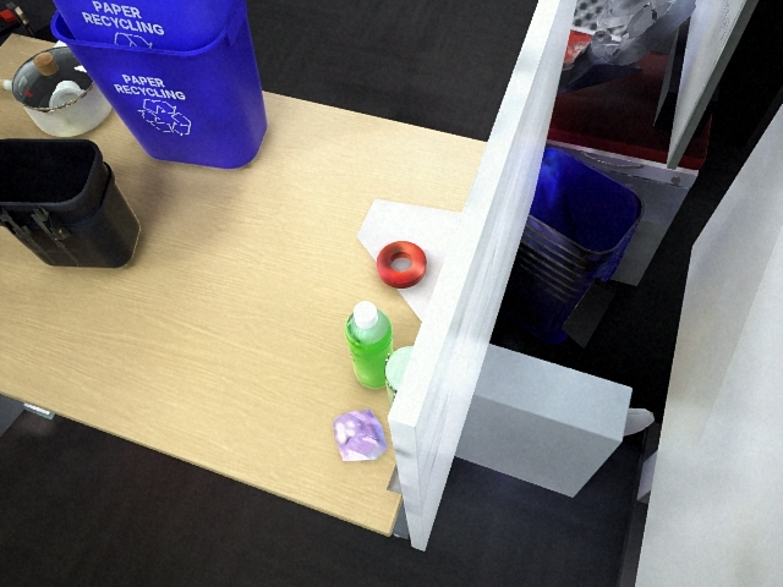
The real width of the red orange tape roll is roughly 85 mm.
